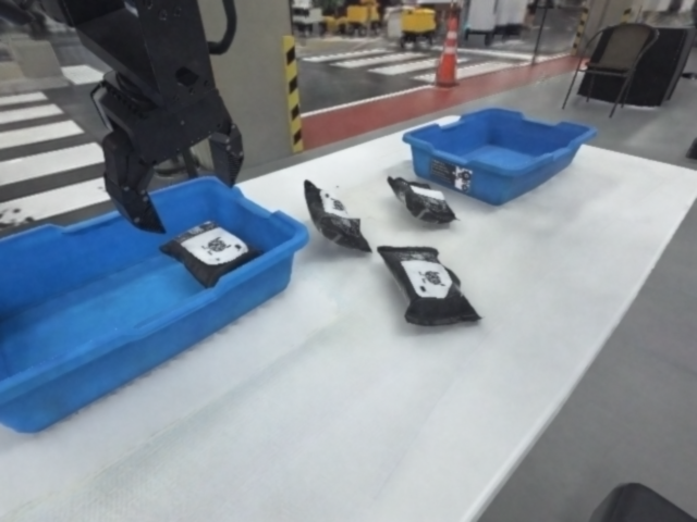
**Question:** Say how far the empty blue bin at [498, 161] is from the black packet at [322, 202].
A. 31.1 inches B. 17.6 inches
**Answer:** B.

**Question:** Say how far pixel [608, 412] is from pixel [518, 371].
A. 42.0 inches B. 20.2 inches C. 87.6 inches
**Answer:** A.

**Question:** Say how far pixel [668, 451] is from pixel [49, 408].
A. 55.9 inches B. 27.7 inches
**Answer:** A.

